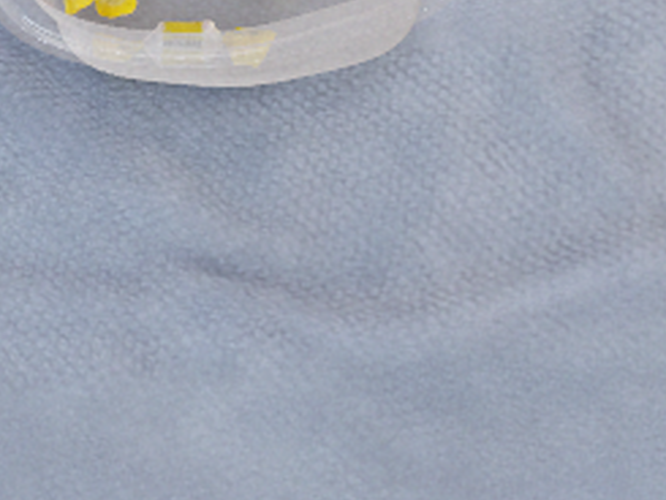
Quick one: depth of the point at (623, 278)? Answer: 63.5 cm
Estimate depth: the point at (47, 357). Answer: 62.5 cm
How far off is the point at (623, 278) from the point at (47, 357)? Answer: 18.4 cm
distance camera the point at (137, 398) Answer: 62.0 cm
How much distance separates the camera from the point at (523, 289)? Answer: 63.5 cm
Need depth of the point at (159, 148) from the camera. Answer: 66.2 cm
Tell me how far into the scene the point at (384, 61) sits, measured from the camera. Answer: 68.2 cm
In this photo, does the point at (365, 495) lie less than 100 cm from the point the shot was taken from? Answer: yes
